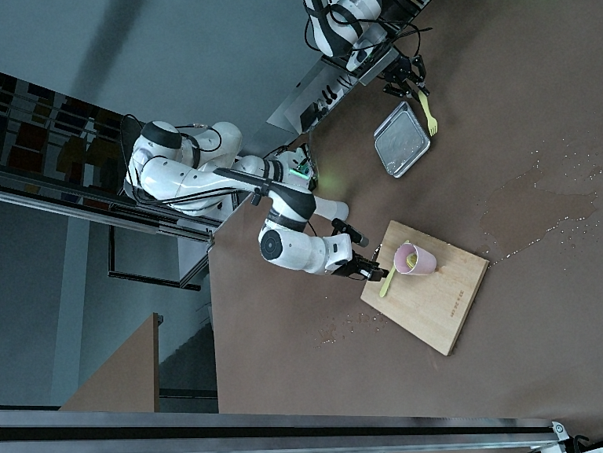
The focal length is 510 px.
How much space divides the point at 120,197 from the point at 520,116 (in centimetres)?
204.1

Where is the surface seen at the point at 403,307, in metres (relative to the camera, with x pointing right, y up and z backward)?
(0.262, -0.210, -1.306)

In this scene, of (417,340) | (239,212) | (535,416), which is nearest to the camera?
(535,416)

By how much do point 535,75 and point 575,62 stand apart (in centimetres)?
8.8

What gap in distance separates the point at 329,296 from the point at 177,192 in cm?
61.4

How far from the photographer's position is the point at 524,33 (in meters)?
1.218

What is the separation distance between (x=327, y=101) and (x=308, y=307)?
1.544 m

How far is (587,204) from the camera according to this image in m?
1.008

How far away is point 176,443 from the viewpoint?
0.509 metres

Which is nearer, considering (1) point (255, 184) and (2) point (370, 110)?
(1) point (255, 184)

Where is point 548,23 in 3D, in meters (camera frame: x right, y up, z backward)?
(0.571, 0.468, -1.171)

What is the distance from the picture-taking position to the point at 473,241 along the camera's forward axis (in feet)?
3.946

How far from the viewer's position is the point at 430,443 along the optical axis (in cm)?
73.1

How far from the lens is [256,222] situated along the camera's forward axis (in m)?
2.030

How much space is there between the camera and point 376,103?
159.9cm

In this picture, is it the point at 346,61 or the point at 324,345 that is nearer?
the point at 324,345

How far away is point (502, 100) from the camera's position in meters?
1.224
